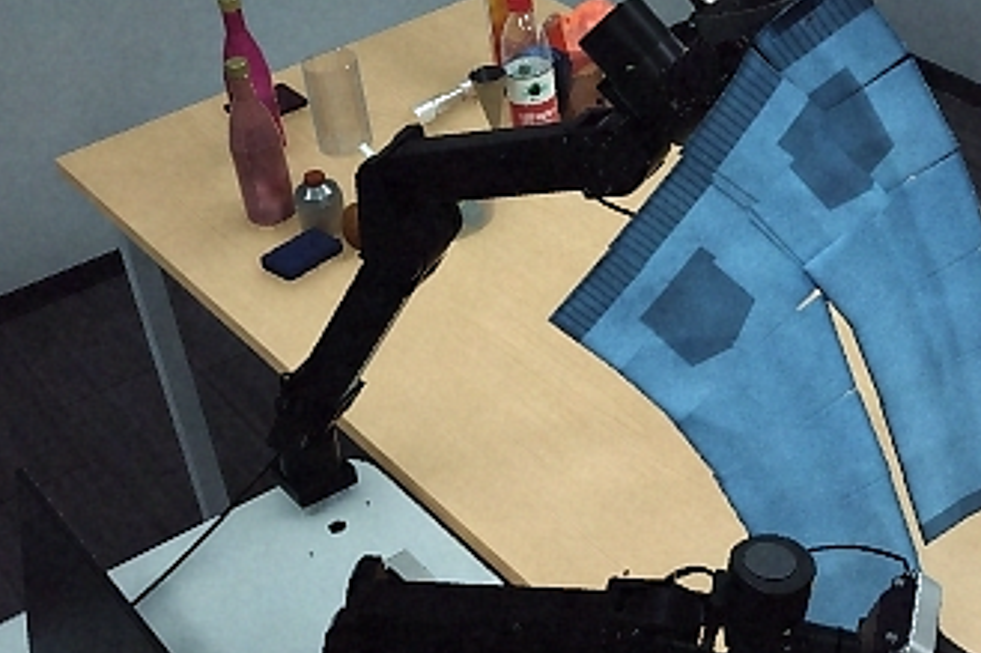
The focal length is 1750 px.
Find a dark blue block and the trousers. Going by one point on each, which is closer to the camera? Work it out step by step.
Dark blue block: pixel (311, 254), depth ≈ 217.0 cm
Trousers: pixel (791, 439), depth ≈ 137.1 cm
Compare the depths: 137.1 < 217.0
Closer: trousers
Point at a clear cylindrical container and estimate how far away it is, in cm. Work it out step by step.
Location: (338, 129)
Edge pixels: (326, 47), (348, 157)
Size in pixels = √((348 - 326)² + (157 - 47)²) = 112 px
Physical size ≈ 15.1 cm
Depth = focal length × physical size / size in pixels = 1750 × 15.1 / 112 = 235.9 cm
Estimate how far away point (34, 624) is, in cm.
153.6
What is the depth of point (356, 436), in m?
1.922
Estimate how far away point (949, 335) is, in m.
1.379
